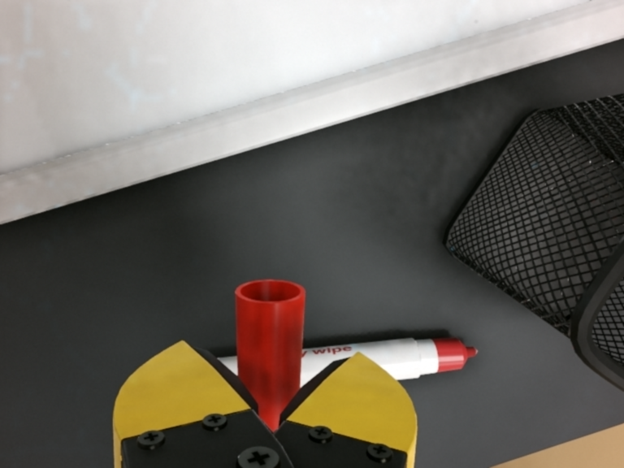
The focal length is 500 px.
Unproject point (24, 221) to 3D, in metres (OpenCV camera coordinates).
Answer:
(-0.114, -0.005, 0.199)

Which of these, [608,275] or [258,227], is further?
[258,227]

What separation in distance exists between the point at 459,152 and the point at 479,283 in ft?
0.191

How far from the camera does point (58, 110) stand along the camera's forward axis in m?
0.184

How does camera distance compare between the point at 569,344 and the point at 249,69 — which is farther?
the point at 569,344

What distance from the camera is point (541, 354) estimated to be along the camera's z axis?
0.229 metres

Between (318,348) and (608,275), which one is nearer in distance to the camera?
(608,275)

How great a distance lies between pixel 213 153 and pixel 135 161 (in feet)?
0.094

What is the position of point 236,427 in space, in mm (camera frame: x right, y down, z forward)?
(-11, 28, 73)

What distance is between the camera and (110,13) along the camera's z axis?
18.0 cm

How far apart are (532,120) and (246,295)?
0.142 metres

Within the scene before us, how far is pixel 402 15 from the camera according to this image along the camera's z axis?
0.188m

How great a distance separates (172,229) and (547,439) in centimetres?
19.8

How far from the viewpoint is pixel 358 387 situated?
9.2cm

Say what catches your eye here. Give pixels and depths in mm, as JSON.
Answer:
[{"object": "black mesh pen holder", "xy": [533, 184], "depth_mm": 211}]

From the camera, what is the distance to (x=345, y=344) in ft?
0.720

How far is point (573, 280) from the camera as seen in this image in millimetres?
220

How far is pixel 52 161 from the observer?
185 mm
